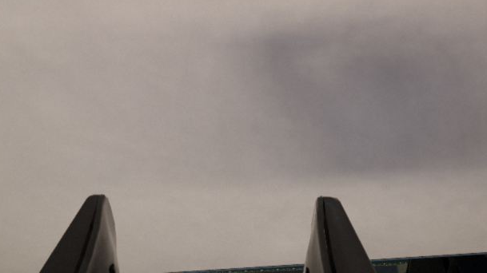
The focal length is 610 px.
Prompt: Align with the surface at (432, 92): left or right? Use a full sentence.
Response: The surface at (432, 92) lies to the gripper's right.

Prompt: Which side would I find the surface at (282, 216) on relative to my fingers, left or right? Use a full sentence.
Response: Measured against the claw, the surface at (282, 216) lies right.

Prompt: How far should the hand move laterally to line up with the surface at (117, 108)? Use a full sentence.
Response: The left/right gap between the gripper fingers and the surface at (117, 108) measures 3.1 centimetres to the left.

Prompt: 5 centimetres forward along the gripper axis — would that still leave it short of the surface at (432, 92)? Yes or no?
Response: Yes.

Prompt: From the fingertips, how far forward (along the gripper axis) is the surface at (117, 108)? Use a full sentence.
Response: In the pointing direction, the distance still to close between the jaws and the surface at (117, 108) is 6.3 centimetres.

